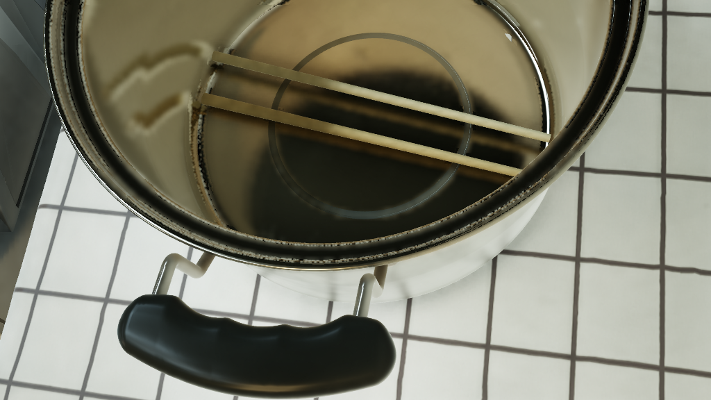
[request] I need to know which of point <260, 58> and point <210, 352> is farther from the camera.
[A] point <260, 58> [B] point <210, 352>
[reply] A
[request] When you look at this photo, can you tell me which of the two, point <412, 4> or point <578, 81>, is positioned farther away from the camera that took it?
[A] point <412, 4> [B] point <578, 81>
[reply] A
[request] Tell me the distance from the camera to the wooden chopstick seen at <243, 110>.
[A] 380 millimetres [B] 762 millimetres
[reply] A
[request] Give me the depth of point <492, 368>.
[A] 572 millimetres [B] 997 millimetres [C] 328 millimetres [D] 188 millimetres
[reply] C
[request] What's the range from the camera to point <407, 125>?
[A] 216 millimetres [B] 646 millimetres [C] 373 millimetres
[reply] C
